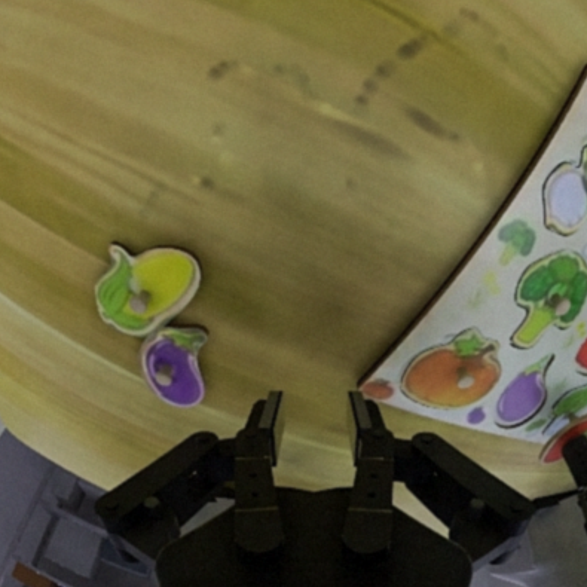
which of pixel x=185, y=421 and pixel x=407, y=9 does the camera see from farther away pixel x=185, y=421
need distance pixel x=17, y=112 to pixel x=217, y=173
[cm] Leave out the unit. 12.9
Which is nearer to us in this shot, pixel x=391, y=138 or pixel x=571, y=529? pixel x=391, y=138
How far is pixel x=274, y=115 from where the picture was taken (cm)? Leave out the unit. 12.7
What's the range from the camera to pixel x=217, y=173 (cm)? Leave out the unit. 14.2
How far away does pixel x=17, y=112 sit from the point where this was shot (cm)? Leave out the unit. 12.8
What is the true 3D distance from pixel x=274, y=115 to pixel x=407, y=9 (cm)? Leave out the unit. 7.2
